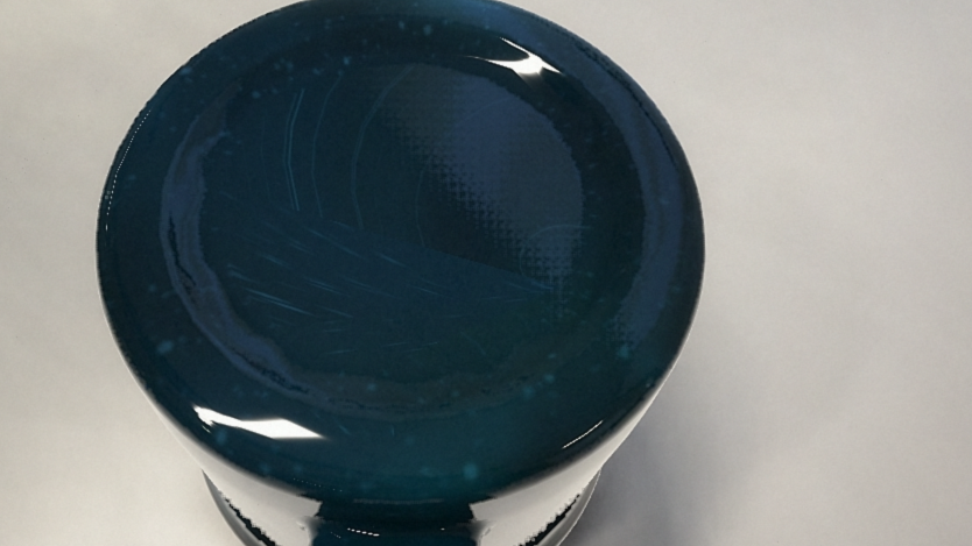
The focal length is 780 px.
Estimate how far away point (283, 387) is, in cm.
10.4
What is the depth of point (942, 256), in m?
0.222
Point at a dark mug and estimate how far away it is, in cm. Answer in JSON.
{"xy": [298, 195], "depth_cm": 12.2}
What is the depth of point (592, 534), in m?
0.185
